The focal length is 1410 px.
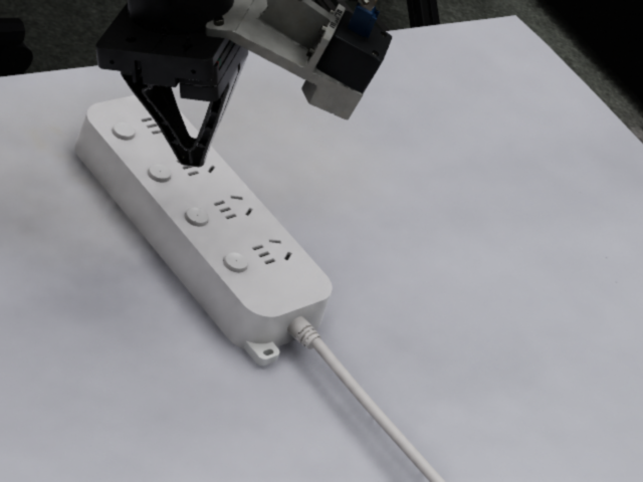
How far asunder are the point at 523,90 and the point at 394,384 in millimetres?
385

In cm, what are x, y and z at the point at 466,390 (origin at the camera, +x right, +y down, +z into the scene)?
(9.0, 9.3, 87.7)

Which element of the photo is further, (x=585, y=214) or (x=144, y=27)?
(x=585, y=214)

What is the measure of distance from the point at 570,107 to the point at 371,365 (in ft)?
1.283

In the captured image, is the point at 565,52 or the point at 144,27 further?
the point at 565,52

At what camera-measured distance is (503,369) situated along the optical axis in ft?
2.962

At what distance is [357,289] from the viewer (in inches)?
36.00

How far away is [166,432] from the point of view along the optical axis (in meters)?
0.777

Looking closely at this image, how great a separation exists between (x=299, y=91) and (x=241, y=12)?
305 mm

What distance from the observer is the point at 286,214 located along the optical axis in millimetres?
948

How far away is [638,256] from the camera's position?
3.416 feet

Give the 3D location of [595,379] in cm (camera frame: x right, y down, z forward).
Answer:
(18.0, 9.1, 92.4)

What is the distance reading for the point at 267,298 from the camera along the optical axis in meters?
0.836

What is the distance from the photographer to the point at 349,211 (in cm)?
97.2

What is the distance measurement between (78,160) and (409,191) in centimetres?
23.9

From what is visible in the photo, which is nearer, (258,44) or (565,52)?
(258,44)

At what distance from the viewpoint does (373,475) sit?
801 mm
